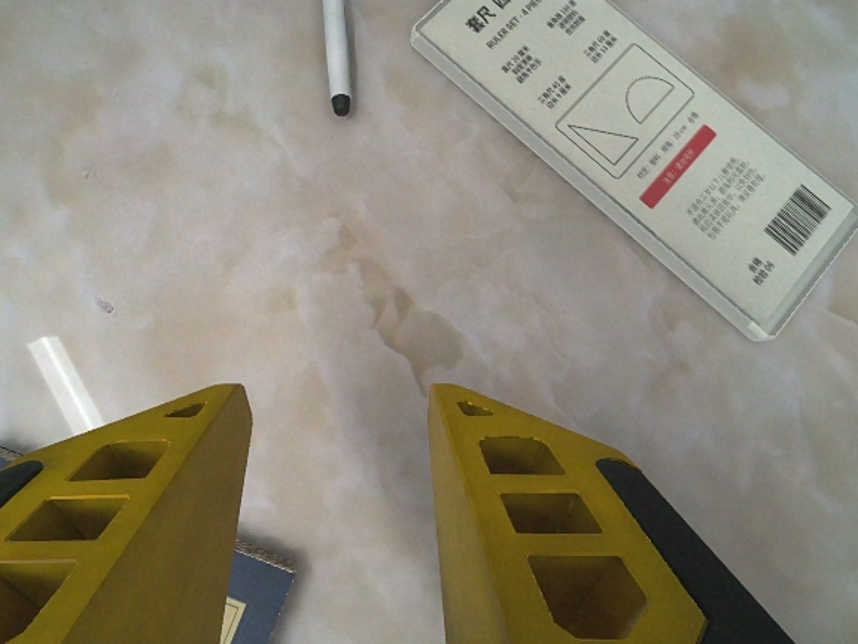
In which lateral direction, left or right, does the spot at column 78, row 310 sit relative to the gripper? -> left
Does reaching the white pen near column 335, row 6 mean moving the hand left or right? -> left
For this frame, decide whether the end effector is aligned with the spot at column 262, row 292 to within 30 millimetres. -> no
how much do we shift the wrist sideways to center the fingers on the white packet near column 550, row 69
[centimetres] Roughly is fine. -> right 8 centimetres
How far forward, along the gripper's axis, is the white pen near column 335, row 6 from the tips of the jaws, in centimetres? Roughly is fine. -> 18 centimetres
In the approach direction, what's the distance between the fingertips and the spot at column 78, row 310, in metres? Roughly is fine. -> 0.08 metres
